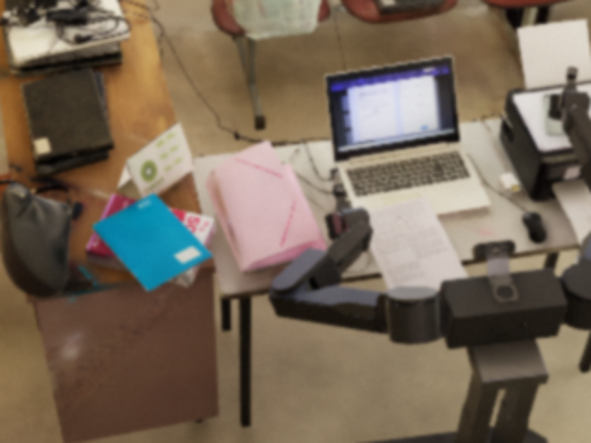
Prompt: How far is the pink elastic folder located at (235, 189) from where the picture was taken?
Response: 3.37 m, roughly.

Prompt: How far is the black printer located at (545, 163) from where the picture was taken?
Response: 3.38 m, roughly.

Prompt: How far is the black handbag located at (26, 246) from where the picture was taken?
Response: 3.18 m, roughly.

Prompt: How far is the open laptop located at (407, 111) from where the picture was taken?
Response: 3.61 m, roughly.

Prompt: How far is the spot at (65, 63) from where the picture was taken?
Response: 3.79 m, roughly.

